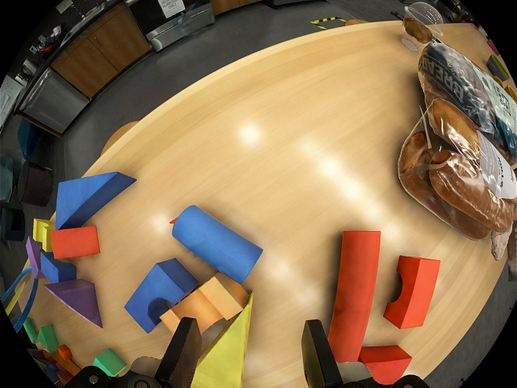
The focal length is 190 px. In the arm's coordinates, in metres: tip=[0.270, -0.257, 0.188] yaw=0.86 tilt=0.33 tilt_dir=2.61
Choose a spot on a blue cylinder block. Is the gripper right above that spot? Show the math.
Blue cylinder block: at (207, 245)
Going straight down, the gripper lands at: (260, 279)
Gap right in the picture: about -0.041 m
Gap up in the picture: about 0.037 m
Picture right, in the arm's axes = (cos(yaw), sin(yaw)) = (cos(0.86), sin(0.86)) = (0.652, 0.758)
Picture up, in the arm's axes = (-sin(yaw), cos(yaw)) = (-0.758, 0.652)
Move = gap right * picture right + gap up * picture up = -0.041 * (0.652, 0.758) + 0.037 * (-0.758, 0.652) = (-0.055, -0.007) m
New position = tip + move = (0.270, -0.257) + (-0.055, -0.007) = (0.215, -0.264) m
Length of the move = sqrt((-0.055)^2 + (-0.007)^2) = 0.055 m
Lined up (within 0.02 m)? 0.055 >= 0.02, so no
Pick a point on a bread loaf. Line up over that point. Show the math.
Bread loaf: at (447, 186)
Going straight down, the gripper lands at: (260, 279)
Gap right in the picture: about 0.172 m
Gap up in the picture: about 0.079 m
Picture right, in the arm's axes = (cos(yaw), sin(yaw)) = (cos(0.86), sin(0.86)) = (0.652, 0.758)
Picture up, in the arm's axes = (-sin(yaw), cos(yaw)) = (-0.758, 0.652)
Move = gap right * picture right + gap up * picture up = 0.172 * (0.652, 0.758) + 0.079 * (-0.758, 0.652) = (0.052, 0.182) m
New position = tip + move = (0.270, -0.257) + (0.052, 0.182) = (0.322, -0.075) m
Length of the move = sqrt(0.052^2 + 0.182^2) = 0.189 m
Lined up before moving (within 0.02 m)? 0.189 >= 0.02, so no
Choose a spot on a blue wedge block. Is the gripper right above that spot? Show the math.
Blue wedge block: at (76, 213)
Going straight down, the gripper lands at: (260, 279)
Gap right in the picture: about -0.234 m
Gap up in the picture: about 0.056 m
Picture right, in the arm's axes = (cos(yaw), sin(yaw)) = (cos(0.86), sin(0.86)) = (0.652, 0.758)
Picture up, in the arm's axes = (-sin(yaw), cos(yaw)) = (-0.758, 0.652)
Move = gap right * picture right + gap up * picture up = -0.234 * (0.652, 0.758) + 0.056 * (-0.758, 0.652) = (-0.195, -0.141) m
New position = tip + move = (0.270, -0.257) + (-0.195, -0.141) = (0.075, -0.398) m
Length of the move = sqrt((-0.195)^2 + (-0.141)^2) = 0.241 m
Lined up (within 0.02 m)? 0.241 >= 0.02, so no
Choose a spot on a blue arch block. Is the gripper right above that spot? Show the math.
Blue arch block: at (172, 288)
Going straight down, the gripper lands at: (260, 279)
Gap right in the picture: about -0.074 m
Gap up in the picture: about -0.004 m
Picture right, in the arm's axes = (cos(yaw), sin(yaw)) = (cos(0.86), sin(0.86)) = (0.652, 0.758)
Picture up, in the arm's axes = (-sin(yaw), cos(yaw)) = (-0.758, 0.652)
Move = gap right * picture right + gap up * picture up = -0.074 * (0.652, 0.758) + (-0.004) * (-0.758, 0.652) = (-0.045, -0.059) m
New position = tip + move = (0.270, -0.257) + (-0.045, -0.059) = (0.225, -0.316) m
Length of the move = sqrt((-0.045)^2 + (-0.059)^2) = 0.074 m
Lined up (within 0.02 m)? 0.074 >= 0.02, so no
